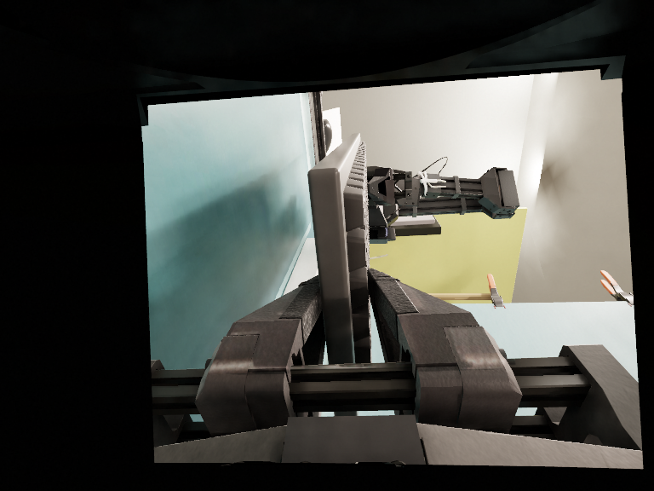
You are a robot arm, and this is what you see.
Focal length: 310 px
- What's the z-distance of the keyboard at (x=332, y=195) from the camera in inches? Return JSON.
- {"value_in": 4.5}
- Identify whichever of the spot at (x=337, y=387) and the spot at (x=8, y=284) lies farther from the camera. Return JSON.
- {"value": "spot at (x=337, y=387)"}
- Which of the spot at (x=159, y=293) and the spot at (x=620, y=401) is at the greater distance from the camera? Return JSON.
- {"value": "spot at (x=159, y=293)"}
